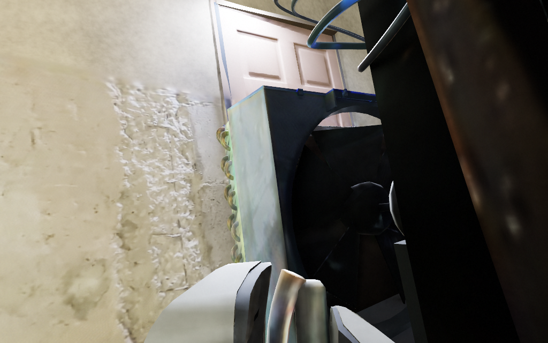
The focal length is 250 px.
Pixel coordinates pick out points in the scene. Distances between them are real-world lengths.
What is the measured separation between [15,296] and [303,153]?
1.046 metres

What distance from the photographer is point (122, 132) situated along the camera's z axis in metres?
1.026

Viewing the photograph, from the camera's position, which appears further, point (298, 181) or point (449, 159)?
point (298, 181)

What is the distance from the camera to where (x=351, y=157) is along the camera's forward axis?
42.5 cm

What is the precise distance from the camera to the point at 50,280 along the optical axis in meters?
0.838

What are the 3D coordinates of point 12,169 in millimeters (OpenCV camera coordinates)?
(-882, -8, 847)

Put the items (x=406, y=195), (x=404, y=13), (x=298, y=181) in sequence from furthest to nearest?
1. (x=298, y=181)
2. (x=406, y=195)
3. (x=404, y=13)

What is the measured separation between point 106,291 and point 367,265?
0.927 m

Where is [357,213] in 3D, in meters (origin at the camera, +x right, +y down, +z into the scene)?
(0.125, 0.062, 0.376)

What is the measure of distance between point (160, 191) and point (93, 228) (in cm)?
25.7

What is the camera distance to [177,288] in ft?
3.317

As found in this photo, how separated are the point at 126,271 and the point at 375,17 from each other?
3.611ft

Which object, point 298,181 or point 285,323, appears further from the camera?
point 298,181

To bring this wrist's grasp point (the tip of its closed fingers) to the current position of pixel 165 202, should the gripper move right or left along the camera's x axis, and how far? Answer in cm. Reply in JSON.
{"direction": "left", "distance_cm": 46.4}

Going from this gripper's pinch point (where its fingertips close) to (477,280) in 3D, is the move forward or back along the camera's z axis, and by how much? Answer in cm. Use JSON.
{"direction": "forward", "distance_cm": 2.8}

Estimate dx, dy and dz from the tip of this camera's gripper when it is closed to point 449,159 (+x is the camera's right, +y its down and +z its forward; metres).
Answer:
(0.081, -0.059, 0.036)

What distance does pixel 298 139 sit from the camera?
0.330 meters

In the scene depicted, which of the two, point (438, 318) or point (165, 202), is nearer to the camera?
point (438, 318)

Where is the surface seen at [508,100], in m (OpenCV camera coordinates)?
(0.075, -0.023, 0.080)

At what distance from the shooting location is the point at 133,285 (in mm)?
944

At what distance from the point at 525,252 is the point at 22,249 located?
3.898 feet

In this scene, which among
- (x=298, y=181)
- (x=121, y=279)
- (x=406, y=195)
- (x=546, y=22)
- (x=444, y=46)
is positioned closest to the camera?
(x=546, y=22)

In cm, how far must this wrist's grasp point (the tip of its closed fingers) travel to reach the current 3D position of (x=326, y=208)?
30.1

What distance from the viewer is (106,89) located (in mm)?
1029

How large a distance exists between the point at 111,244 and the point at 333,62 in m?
1.652

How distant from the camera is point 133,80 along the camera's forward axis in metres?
1.086

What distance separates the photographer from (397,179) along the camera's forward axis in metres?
0.156
